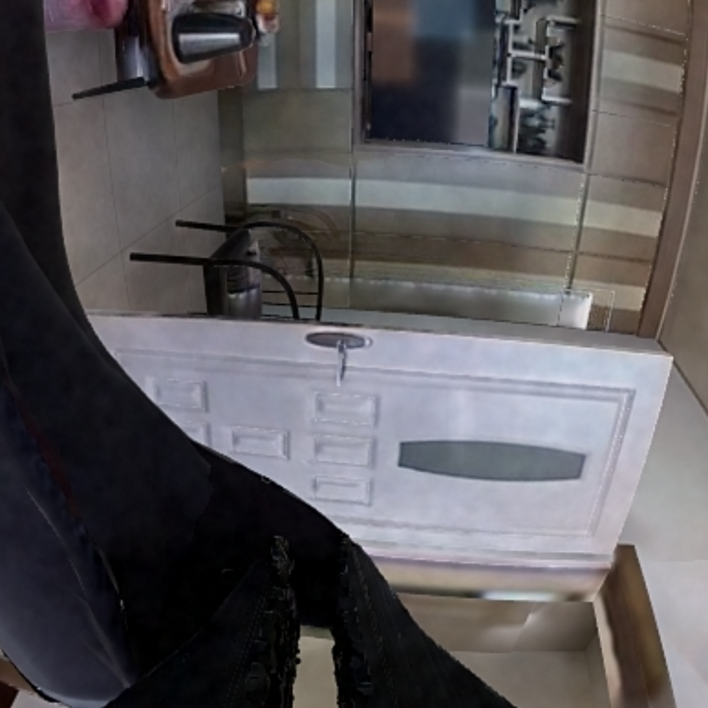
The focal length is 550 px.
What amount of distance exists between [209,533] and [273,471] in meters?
1.668

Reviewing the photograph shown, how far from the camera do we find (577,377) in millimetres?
1481

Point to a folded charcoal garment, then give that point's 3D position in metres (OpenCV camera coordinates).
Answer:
(94,573), at (-0.030, 0.025, 0.055)

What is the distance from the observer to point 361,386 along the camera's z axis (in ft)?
5.129

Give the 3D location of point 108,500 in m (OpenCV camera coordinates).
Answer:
(-0.027, 0.016, 0.054)

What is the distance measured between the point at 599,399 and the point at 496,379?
321 millimetres

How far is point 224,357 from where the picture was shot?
1.577 metres

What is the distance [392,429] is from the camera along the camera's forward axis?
1.598 m

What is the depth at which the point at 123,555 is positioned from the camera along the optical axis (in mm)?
56

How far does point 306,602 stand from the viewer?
0.277 ft

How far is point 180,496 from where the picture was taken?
7.4 centimetres

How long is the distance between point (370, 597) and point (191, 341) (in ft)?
5.197

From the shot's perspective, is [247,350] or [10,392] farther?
[247,350]

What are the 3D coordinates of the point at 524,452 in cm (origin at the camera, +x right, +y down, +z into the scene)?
(51.2, 29.2, 157.9)

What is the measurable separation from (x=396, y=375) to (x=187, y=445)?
1471 millimetres

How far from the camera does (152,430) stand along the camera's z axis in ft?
0.238

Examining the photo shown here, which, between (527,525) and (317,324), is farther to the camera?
(527,525)

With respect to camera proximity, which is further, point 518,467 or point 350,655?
point 518,467
